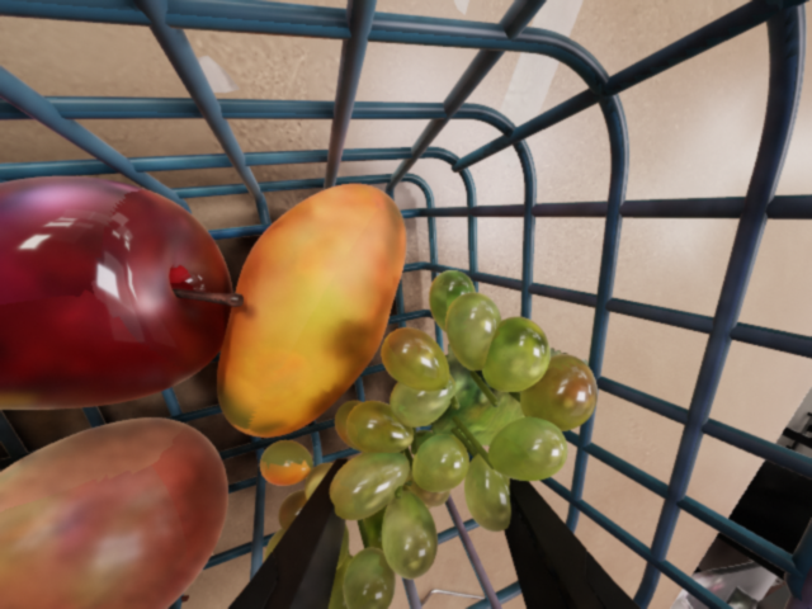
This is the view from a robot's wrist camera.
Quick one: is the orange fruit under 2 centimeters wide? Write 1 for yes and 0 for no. 0
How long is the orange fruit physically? around 9.7 centimeters
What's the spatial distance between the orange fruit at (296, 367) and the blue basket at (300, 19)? around 9.1 centimeters
